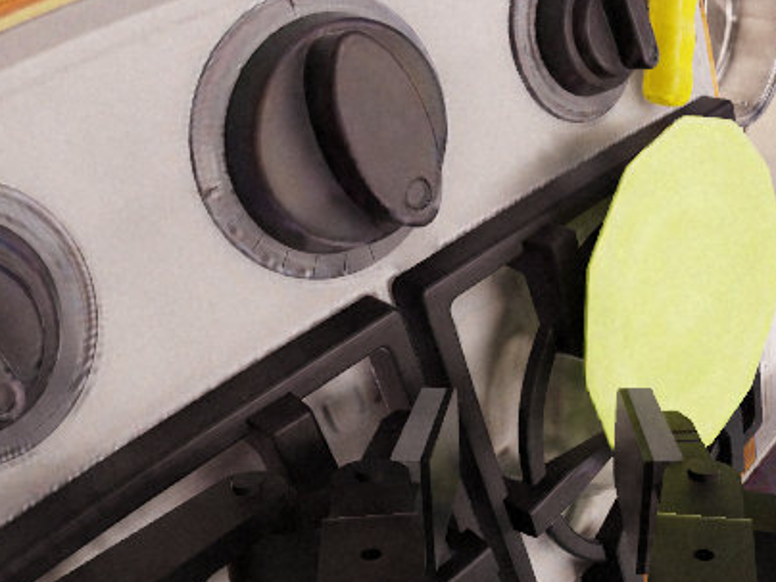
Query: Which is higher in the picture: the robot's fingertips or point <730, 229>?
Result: Point <730, 229>
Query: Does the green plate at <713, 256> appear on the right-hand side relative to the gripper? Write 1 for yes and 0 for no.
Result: 1
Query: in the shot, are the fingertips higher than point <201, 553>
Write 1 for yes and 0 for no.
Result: 1
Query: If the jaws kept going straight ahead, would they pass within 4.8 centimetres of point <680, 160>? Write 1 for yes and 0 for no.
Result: 0
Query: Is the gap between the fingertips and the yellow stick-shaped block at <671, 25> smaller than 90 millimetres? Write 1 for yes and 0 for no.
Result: 0
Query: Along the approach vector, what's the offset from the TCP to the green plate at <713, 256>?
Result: 7.3 centimetres
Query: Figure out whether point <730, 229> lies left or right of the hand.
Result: Right
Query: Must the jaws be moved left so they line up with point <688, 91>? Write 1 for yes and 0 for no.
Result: 0
